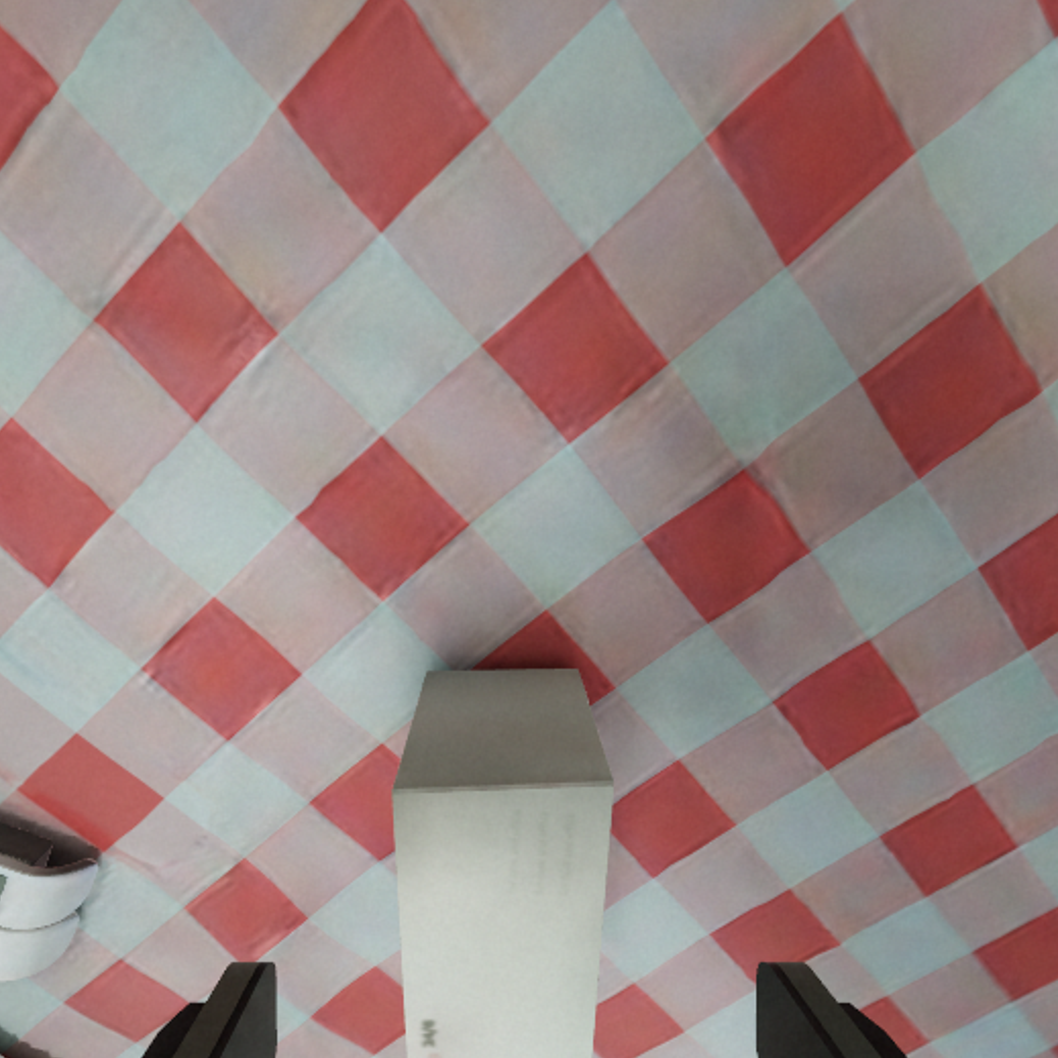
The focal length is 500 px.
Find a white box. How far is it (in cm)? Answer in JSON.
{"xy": [463, 822], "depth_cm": 12.4}
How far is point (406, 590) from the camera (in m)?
0.170
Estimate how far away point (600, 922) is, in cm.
13.4
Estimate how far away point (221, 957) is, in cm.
21.4
